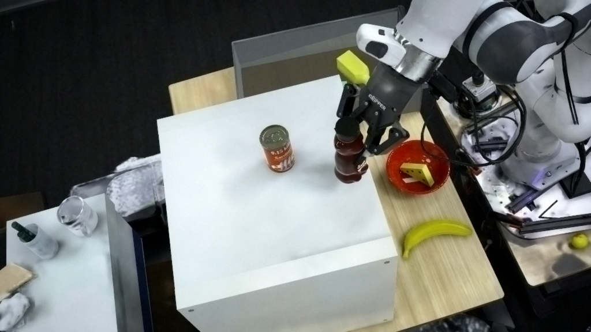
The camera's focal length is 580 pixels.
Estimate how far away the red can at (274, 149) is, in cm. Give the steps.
Physical span ≈ 5.0 cm
Edge pixels: (264, 153), (290, 144)
Span in pixels = √((290 - 264)² + (153 - 144)²) = 28 px
Distance = focal length × physical span / span in pixels = 580 × 5.0 / 28 = 103.6 cm
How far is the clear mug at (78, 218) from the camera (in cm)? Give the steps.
Physical span ≈ 11.1 cm
Edge pixels: (62, 201), (91, 231)
Span in pixels = √((91 - 62)² + (231 - 201)²) = 42 px
Distance = focal length × physical span / span in pixels = 580 × 11.1 / 42 = 153.3 cm
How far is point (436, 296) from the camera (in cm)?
135.3
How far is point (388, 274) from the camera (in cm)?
105.6
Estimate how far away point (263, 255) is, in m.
1.016
